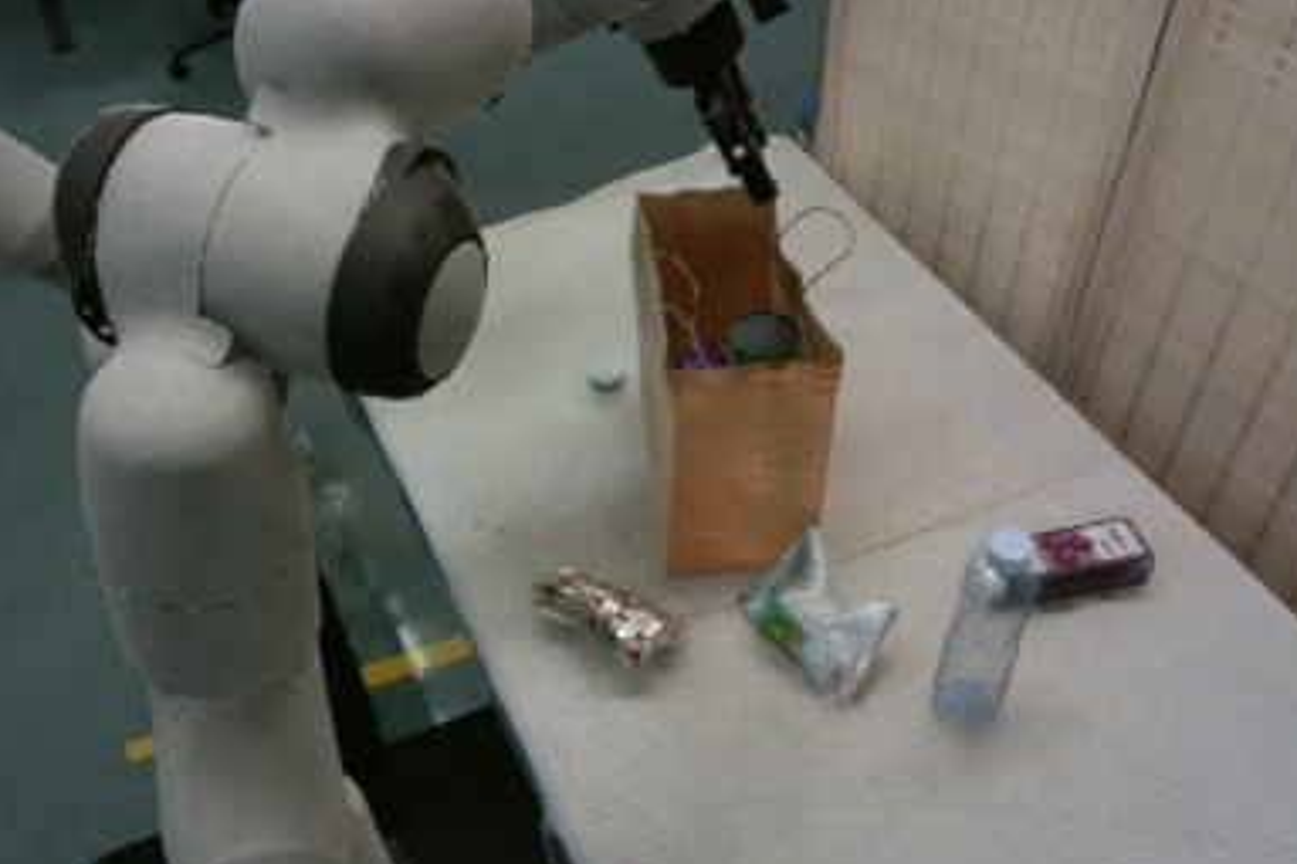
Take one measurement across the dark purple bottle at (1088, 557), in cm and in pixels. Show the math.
Physical size ≈ 6.9 cm
Edge pixels: (1083, 525), (1096, 595)
Apparent size = √((1096 - 1083)² + (595 - 525)²) = 71 px
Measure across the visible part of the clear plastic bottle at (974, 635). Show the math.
Physical size ≈ 6.3 cm
Edge pixels: (948, 627), (1019, 649)
Apparent size = √((1019 - 948)² + (649 - 627)²) = 74 px
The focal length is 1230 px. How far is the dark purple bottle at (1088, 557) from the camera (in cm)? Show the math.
Depth = focal length · physical size / apparent size = 1230 · 6.9 / 71 = 119.5 cm
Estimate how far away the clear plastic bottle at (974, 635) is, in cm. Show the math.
Depth = focal length · physical size / apparent size = 1230 · 6.3 / 74 = 104.7 cm
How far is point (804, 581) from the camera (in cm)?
119.7
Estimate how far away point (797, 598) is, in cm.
117.8
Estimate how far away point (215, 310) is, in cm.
56.5
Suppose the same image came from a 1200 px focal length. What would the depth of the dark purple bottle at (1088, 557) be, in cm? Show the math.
Depth = focal length · physical size / apparent size = 1200 · 6.9 / 71 = 116.6 cm
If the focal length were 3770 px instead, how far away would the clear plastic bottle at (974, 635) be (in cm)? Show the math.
Depth = focal length · physical size / apparent size = 3770 · 6.3 / 74 = 321.0 cm
